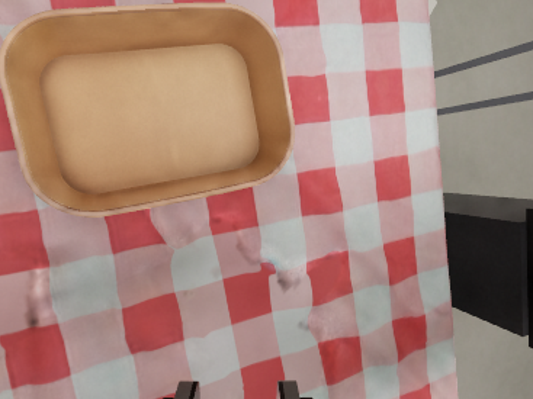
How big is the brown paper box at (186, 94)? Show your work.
Real size ≈ 16.6 cm
Endpoints: (10, 124), (287, 78)
Size in the image = sqrt((287 - 10)^2 + (124 - 78)^2) = 281 px
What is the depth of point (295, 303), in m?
0.311
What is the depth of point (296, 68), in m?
0.294
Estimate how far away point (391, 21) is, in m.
0.319
